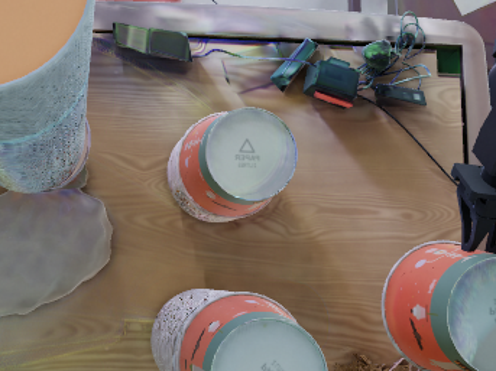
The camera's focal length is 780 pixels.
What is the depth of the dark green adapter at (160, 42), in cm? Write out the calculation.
Real size: about 13.2 cm
Edge pixels: (112, 35), (190, 47)
Size in the image = sqrt((190 - 112)^2 + (47 - 35)^2) = 79 px
Depth = focal length * real size / size in the image = 780 * 13.2 / 79 = 130.3 cm
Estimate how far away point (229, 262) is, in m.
1.31
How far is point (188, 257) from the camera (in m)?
1.30
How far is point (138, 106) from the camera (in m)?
1.33
